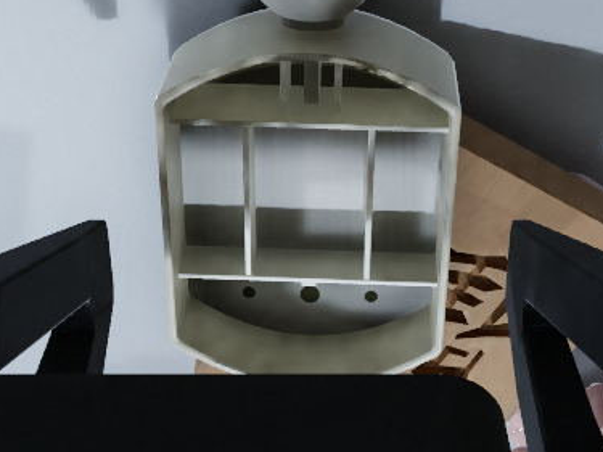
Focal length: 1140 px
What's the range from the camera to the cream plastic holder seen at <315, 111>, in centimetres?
About 17.8 cm.

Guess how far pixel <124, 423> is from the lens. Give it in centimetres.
About 9.1 cm.

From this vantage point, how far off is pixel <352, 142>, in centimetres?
About 18.6 cm.

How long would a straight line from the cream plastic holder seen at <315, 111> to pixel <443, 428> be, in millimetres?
About 97 mm.

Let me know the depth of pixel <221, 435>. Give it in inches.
About 3.6 in.

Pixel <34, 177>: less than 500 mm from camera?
Yes.

